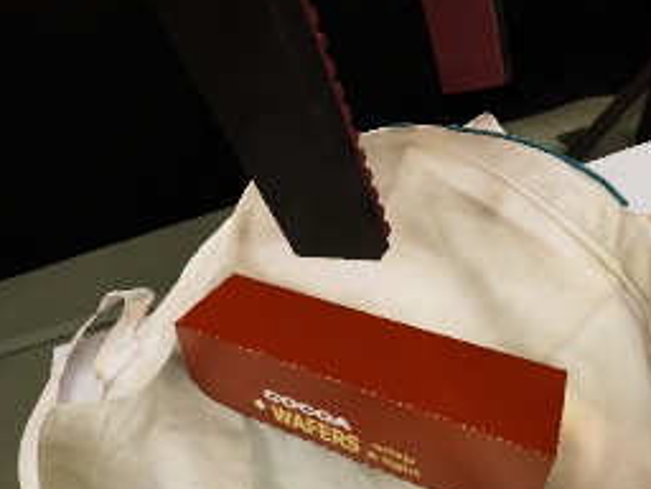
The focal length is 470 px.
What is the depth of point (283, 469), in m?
0.242
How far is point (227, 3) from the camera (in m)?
0.068
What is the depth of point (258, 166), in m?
0.090
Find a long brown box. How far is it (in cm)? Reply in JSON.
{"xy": [507, 452], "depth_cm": 18.0}
